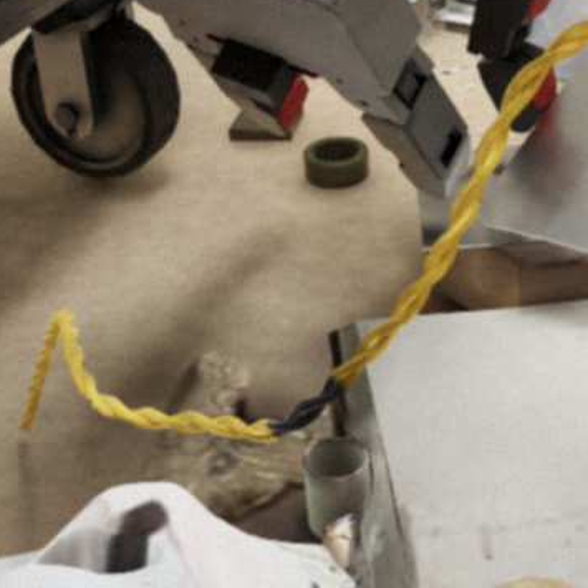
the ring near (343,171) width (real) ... 0.053 m
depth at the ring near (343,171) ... 1.114 m
